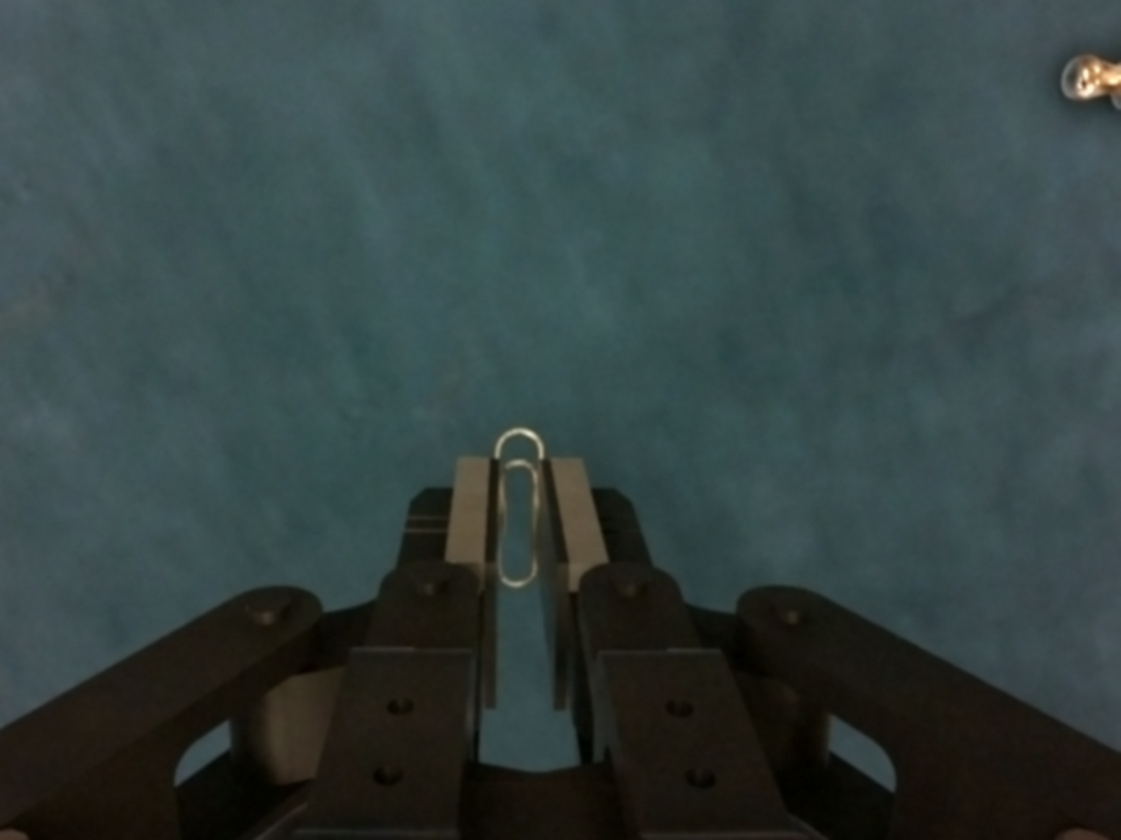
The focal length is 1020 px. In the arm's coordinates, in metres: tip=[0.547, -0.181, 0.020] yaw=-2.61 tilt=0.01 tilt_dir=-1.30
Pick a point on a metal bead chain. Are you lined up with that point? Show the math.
Metal bead chain: at (1087, 75)
Where the gripper would land: (512, 399)
Offset right in the image ≈ 0.107 m
Offset up in the image ≈ 0.068 m
Image right, in the arm's axes = (cos(yaw), sin(yaw)) = (cos(-2.61), sin(-2.61)) = (-0.862, -0.507)
Image up, in the arm's axes = (-sin(yaw), cos(yaw)) = (0.507, -0.862)
Move = offset right × image right + offset up × image up = 0.107 × (-0.862, -0.507) + 0.068 × (0.507, -0.862) = (-0.058, -0.113) m
New position = tip + move = (0.547, -0.181) + (-0.058, -0.113) = (0.489, -0.294) m
Length of the move = √((-0.058)² + (-0.113)²) = 0.127 m
Lined up (within 0.02 m)? 0.127 ≥ 0.02, so no
